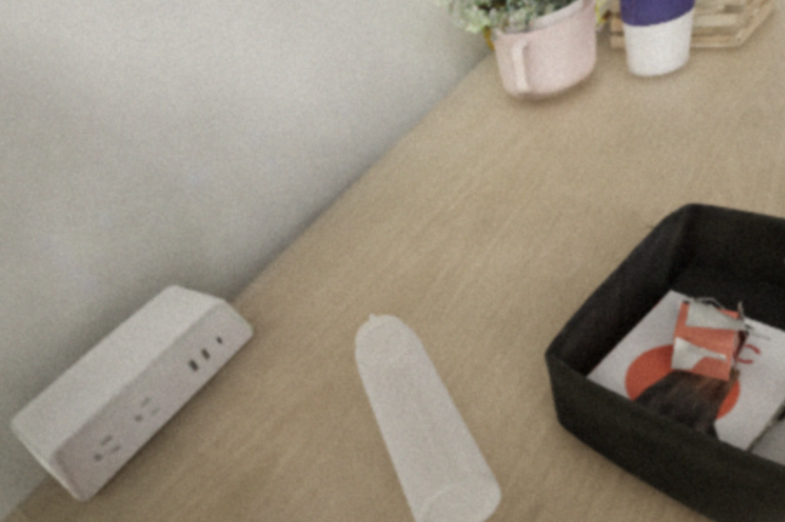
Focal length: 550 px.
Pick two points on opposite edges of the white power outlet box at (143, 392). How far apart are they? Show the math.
Physical span ~ 9.4 cm
Endpoints: (95, 344), (170, 419)
Span in pixels = sqrt((170 - 95)**2 + (419 - 344)**2) = 106 px
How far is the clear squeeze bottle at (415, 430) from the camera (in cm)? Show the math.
Physical span ~ 4.9 cm
Endpoints: (384, 443), (459, 413)
Span in pixels = sqrt((459 - 384)**2 + (443 - 413)**2) = 81 px
Depth = focal length * physical span / span in pixels = 550 * 4.9 / 81 = 33.3 cm
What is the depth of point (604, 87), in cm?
66.9
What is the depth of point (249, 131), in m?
0.584
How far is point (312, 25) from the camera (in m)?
0.621
